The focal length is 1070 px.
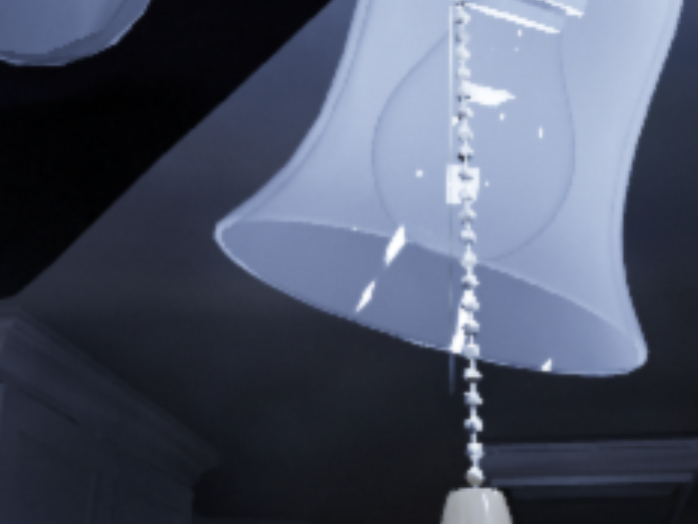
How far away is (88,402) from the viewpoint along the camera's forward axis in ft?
6.18

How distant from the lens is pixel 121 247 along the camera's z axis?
4.534 ft

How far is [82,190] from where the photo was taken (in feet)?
1.98

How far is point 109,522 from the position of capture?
1.95 meters

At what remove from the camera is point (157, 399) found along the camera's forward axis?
203.2 centimetres

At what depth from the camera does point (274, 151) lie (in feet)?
3.73

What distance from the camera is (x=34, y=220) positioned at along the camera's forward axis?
2.075ft

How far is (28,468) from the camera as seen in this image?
169.8cm

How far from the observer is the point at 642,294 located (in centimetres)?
146.8
